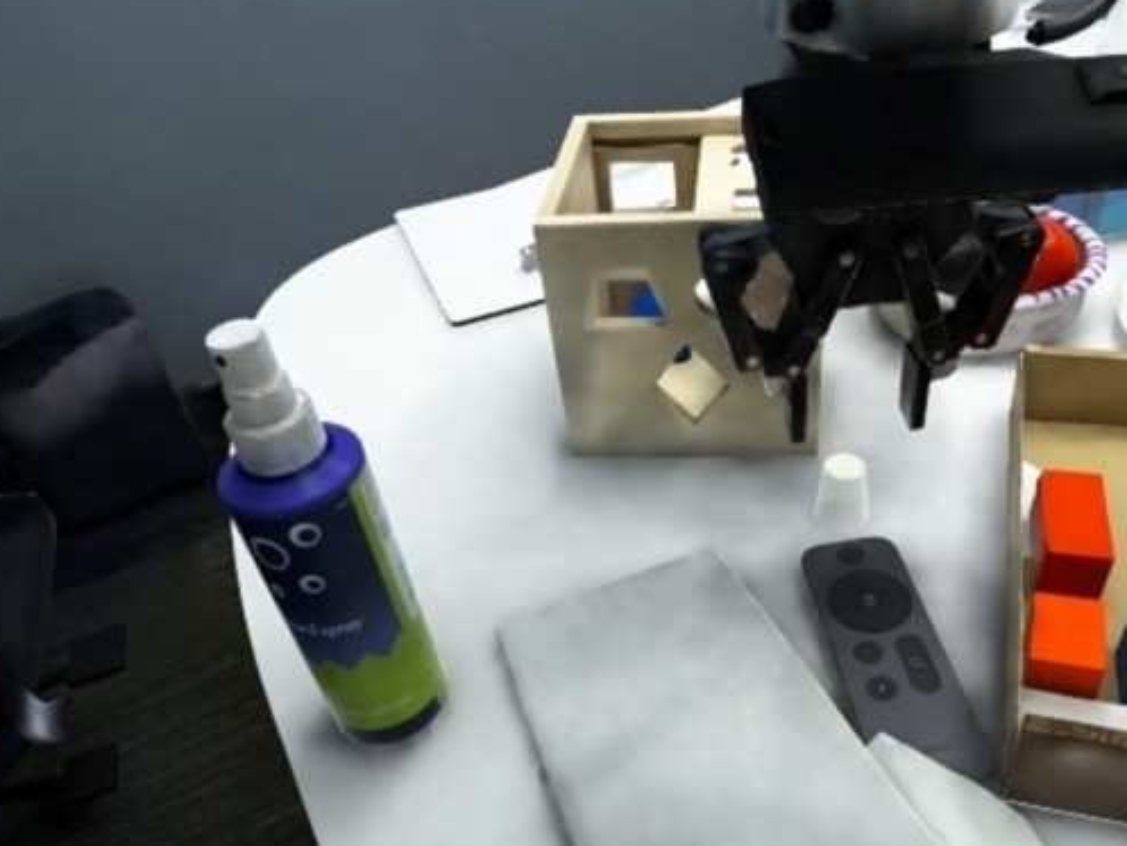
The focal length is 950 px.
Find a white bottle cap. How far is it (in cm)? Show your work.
Position in the image: (837, 511)
Edge pixels: (841, 454), (841, 532)
Span in the image = 532 − 454 = 78 px
Actual span ≈ 4.0 cm
Distance = focal length × actual span ÷ span in the image = 950 × 4.0 ÷ 78 = 48.7 cm
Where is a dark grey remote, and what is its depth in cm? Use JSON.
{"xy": [933, 713], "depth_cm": 39.3}
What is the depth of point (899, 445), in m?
0.537
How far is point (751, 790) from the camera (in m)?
0.364
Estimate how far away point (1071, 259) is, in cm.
59.6
